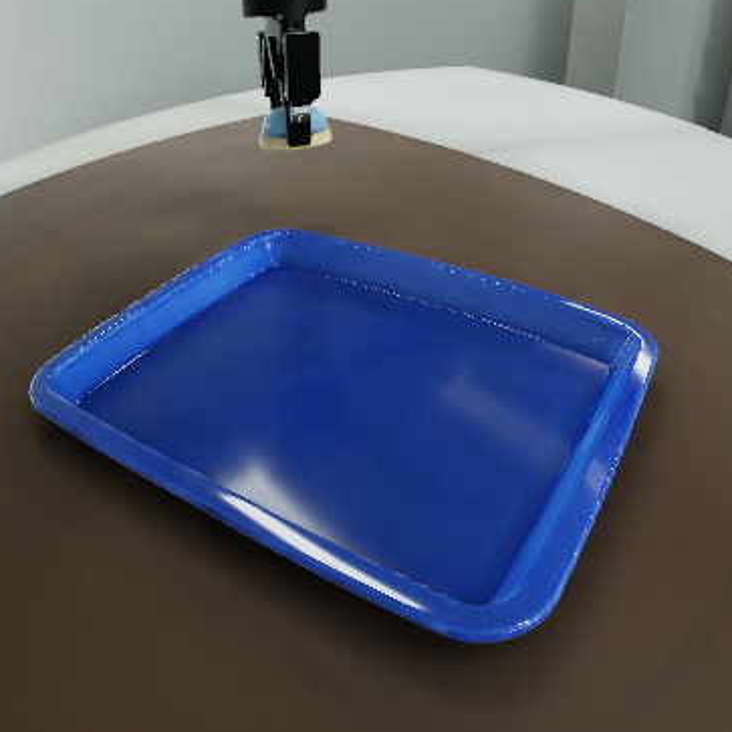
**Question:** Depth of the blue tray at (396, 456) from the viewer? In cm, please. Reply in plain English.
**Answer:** The depth is 30.8cm.

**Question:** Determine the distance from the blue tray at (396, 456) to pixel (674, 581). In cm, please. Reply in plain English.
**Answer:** Estimated: 15.3cm.

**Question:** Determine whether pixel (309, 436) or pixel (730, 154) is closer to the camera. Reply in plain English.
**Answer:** Pixel (309, 436) is the nearer one.

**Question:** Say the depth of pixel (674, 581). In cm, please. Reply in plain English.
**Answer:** Its depth is about 23.8cm.

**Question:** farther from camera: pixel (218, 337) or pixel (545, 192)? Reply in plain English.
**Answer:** Pixel (545, 192) is further away.

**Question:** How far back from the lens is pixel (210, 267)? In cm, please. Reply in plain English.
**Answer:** Pixel (210, 267) sits about 45.1cm away.

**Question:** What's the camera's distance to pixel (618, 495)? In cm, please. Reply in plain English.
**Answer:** Roughly 28.4cm.

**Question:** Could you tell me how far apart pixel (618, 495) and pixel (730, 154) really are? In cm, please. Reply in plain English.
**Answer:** 103.2cm or so.

